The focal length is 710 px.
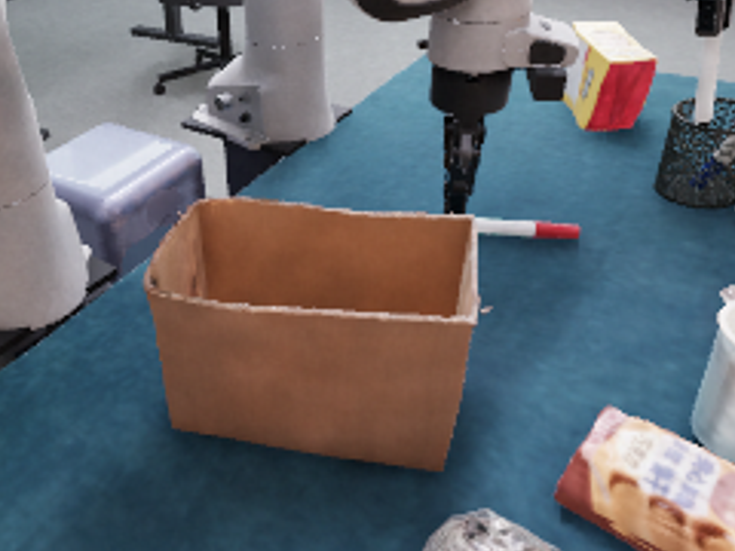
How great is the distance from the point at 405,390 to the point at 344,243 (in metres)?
0.146

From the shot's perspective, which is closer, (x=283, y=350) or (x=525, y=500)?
(x=283, y=350)

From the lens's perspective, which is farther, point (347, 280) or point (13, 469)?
point (347, 280)

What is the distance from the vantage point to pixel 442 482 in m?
0.586

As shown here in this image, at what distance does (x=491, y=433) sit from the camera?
2.065 feet

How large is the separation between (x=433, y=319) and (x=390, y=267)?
0.147 meters

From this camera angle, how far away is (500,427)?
2.085 ft

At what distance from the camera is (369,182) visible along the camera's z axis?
950 mm

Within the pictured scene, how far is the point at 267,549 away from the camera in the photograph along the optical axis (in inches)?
20.55

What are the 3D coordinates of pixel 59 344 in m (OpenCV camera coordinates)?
(-0.310, 0.070, 0.670)

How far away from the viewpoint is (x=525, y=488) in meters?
0.589

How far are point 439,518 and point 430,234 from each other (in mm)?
219

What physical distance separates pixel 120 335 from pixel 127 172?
0.294m

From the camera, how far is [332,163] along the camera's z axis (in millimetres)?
988

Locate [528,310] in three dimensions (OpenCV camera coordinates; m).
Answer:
(0.142, 0.032, 0.758)

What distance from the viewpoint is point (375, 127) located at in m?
1.081

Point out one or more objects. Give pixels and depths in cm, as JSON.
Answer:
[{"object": "brown biscuit snack packet", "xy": [669, 491], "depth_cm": 54.5}, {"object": "cardboard box", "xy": [326, 332], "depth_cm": 51.0}]

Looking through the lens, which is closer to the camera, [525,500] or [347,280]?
[525,500]
